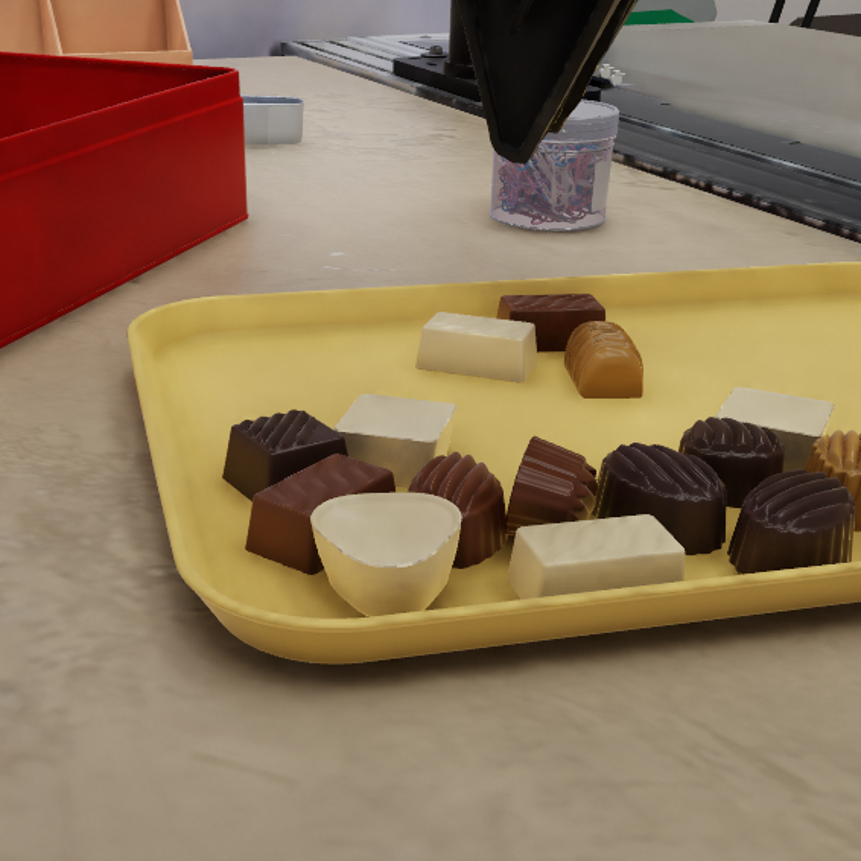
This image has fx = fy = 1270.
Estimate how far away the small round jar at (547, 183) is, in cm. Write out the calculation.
True span ≈ 5.4 cm
Edge pixels: (491, 183), (608, 183)
Apparent span = 608 - 491 = 117 px
Distance from the camera = focal length * true span / apparent span = 1270 * 5.4 / 117 = 58.6 cm
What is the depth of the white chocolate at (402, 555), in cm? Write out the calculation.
True span ≈ 2.9 cm
Edge pixels: (319, 555), (454, 555)
Apparent span = 454 - 319 = 135 px
Distance from the camera = focal length * true span / apparent span = 1270 * 2.9 / 135 = 27.3 cm
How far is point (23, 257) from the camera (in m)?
0.433
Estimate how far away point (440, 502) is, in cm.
28.3
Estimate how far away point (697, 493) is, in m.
0.295
